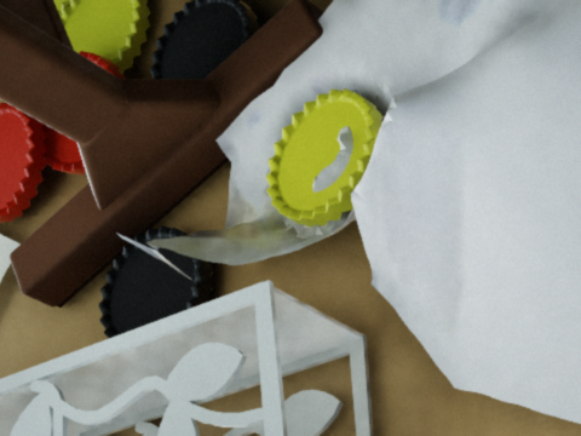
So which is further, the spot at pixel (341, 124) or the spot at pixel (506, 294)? The spot at pixel (341, 124).
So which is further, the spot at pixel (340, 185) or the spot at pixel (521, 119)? The spot at pixel (340, 185).
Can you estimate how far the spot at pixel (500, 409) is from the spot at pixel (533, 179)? 5.1 centimetres.
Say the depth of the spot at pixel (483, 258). 33.9 centimetres.
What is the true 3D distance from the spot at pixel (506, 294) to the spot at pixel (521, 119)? 3.5 centimetres.
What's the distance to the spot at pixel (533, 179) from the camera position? 32.9 centimetres.
